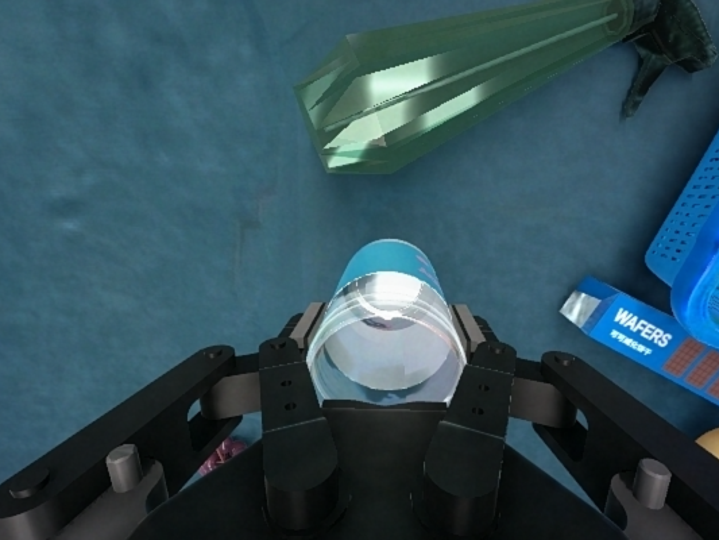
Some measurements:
**Question:** What's the spatial distance between point (362, 412) and the green spray bottle seen at (363, 89), in cm?
**Answer:** 20.7

**Question:** Which of point (513, 485) or the green spray bottle seen at (363, 89) is the shorter distance from the camera?
**Answer:** point (513, 485)

**Question:** distance camera point (312, 204)
(in cm)
**Answer:** 32.6

**Question:** Tell me if point (486, 299) is nearer to the camera than 20 cm.
**Answer:** No

**Question:** Looking at this photo, is point (520, 103) farther from the camera than point (362, 412)?
**Answer:** Yes

**Question:** I'd like to know the distance between point (312, 204) and point (486, 299). (in cm)
**Answer:** 19.2

